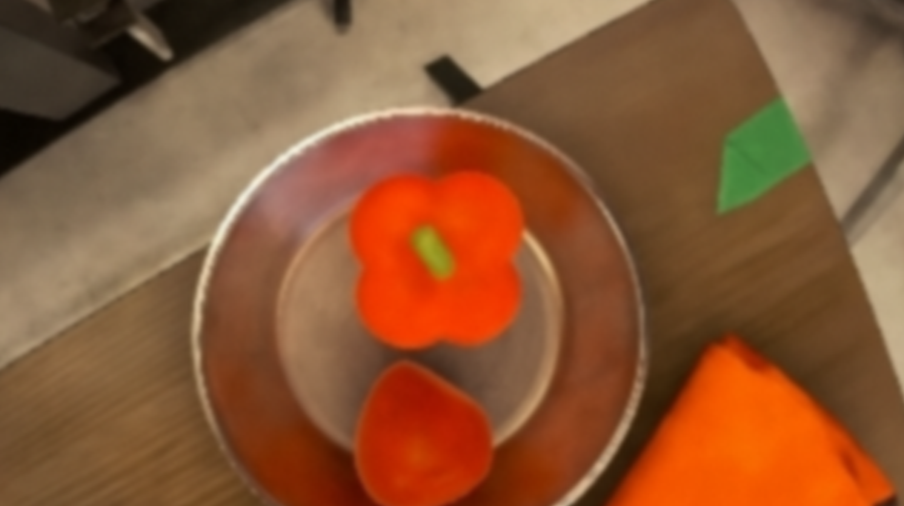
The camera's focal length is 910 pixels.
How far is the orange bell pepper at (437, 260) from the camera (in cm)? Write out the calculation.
True span ~ 4.1 cm
Edges: (434, 180), (441, 339)
Apparent span = sqrt((441 - 434)**2 + (339 - 180)**2) = 159 px
Depth = focal length * true span / apparent span = 910 * 4.1 / 159 = 23.5 cm
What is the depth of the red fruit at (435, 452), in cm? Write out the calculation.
True span ~ 4.1 cm
Edges: (360, 415), (484, 477)
Apparent span = sqrt((484 - 360)**2 + (477 - 415)**2) = 139 px
Depth = focal length * true span / apparent span = 910 * 4.1 / 139 = 26.8 cm
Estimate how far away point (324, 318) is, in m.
0.287
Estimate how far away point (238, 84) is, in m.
0.953
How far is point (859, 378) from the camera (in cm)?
29.0
